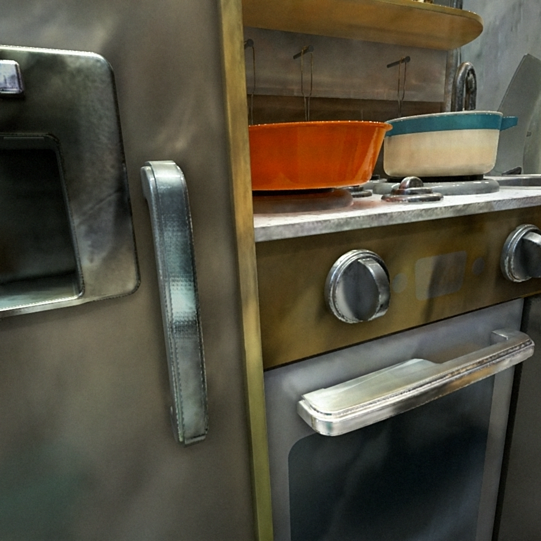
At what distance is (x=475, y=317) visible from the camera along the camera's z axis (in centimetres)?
36.5

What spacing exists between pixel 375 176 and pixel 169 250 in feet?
1.44

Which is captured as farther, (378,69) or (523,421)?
(378,69)

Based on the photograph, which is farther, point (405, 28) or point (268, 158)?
point (405, 28)

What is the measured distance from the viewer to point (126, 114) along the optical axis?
19.7 cm

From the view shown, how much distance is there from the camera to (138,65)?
0.19m

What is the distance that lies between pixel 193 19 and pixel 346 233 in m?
0.16

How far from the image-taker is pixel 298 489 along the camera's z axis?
1.016 ft

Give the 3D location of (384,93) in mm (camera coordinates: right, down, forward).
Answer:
(204, -317, 689)

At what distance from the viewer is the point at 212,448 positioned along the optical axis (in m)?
0.26

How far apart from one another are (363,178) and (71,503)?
28.9 centimetres

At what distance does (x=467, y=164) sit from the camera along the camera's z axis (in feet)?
1.29

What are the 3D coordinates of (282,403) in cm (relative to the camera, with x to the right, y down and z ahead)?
(0.9, 9.8, 28.4)

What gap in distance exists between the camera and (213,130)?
0.22 metres

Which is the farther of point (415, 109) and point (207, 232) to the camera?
point (415, 109)

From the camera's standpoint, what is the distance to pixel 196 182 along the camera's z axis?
0.22 m

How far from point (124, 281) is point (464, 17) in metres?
0.63
